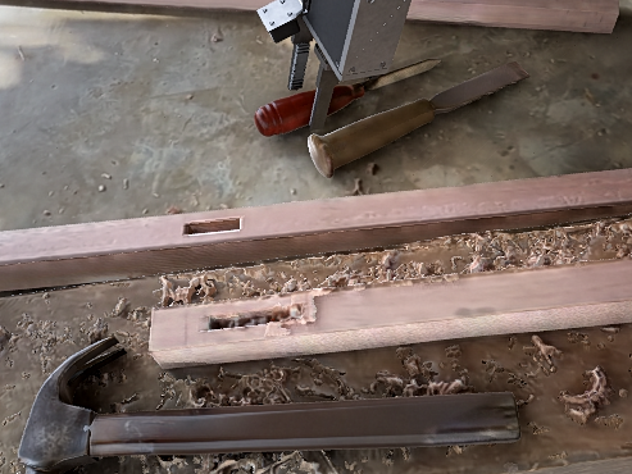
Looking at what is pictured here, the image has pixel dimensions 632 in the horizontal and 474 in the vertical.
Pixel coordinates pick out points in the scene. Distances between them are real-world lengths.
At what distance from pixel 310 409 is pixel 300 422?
0.010 metres

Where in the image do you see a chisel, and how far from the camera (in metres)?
(301, 104), 0.662 metres

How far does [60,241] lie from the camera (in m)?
0.575

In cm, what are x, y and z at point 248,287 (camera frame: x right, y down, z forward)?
(-4.8, 3.6, 50.0)

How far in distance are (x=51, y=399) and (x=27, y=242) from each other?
7.20 inches

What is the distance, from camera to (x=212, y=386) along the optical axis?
0.466 m

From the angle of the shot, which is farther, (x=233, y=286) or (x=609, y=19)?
(x=609, y=19)

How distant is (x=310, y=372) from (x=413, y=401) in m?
0.073

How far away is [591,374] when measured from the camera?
0.451m

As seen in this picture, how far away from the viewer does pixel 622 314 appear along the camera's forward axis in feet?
1.503

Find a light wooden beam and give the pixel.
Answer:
(600, 294)

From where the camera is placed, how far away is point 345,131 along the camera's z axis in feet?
2.088

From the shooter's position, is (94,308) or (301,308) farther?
(94,308)

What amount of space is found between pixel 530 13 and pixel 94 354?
20.67 inches

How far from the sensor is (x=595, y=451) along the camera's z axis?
0.431m

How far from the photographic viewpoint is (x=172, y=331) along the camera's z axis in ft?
1.481

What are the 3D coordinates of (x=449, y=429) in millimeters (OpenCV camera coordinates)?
(79, 114, 422)

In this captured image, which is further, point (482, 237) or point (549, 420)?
point (482, 237)

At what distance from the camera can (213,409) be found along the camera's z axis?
43.8 centimetres
